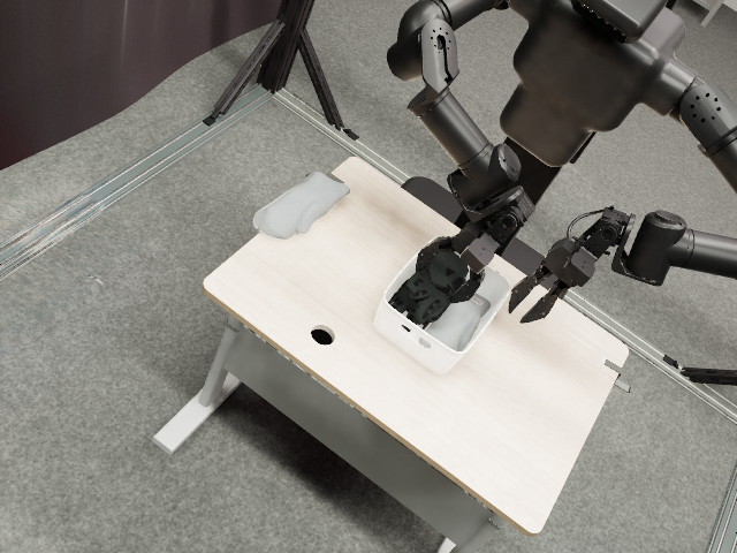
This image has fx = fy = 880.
In this picture, how far from the camera is the surface at <295, 339>?
[a] 1.71 m
[b] 3.24 m
a
depth from camera for the grey mitten at <306, 206>
[a] 0.61 m
[b] 1.08 m
[c] 1.91 m
[d] 0.35 m
c
depth of the white plastic basket at <437, 354>
[a] 1.11 m
[b] 1.73 m
b
Depth ordering question: the surface at <279, 57> in front of the surface at <464, 289> relative to the camera?
[a] Yes
[b] No
b
camera to the surface at <249, 65> distance pls
[a] 5.36 m
[b] 2.97 m
[c] 1.65 m
b
How far into the scene is the surface at <215, 80>, counting from the camera?
[a] 3.14 m
[b] 1.98 m
a
Checking: how far is the surface at <311, 354> from my camera right now?
[a] 0.43 m
[b] 1.70 m
[c] 0.85 m
b
Estimate, in the real 3D scene, the distance from the grey mitten at <306, 206> to the white plastic basket at <437, 354>.
[a] 0.45 m
[b] 0.76 m
a
